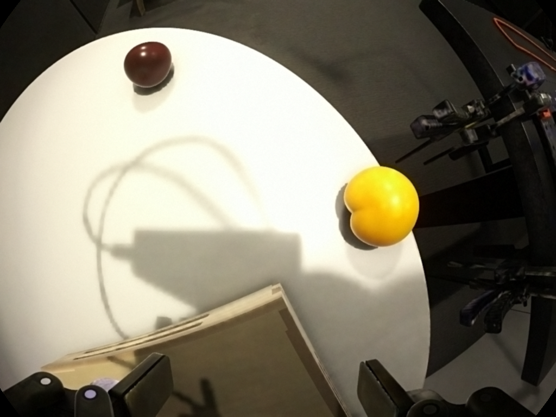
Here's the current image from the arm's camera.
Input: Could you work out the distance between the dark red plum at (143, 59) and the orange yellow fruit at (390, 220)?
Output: about 258 millimeters
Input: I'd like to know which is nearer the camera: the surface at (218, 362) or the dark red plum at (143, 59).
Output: the surface at (218, 362)
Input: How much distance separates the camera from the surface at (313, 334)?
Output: about 176 millimeters
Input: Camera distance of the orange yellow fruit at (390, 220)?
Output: about 141 millimeters
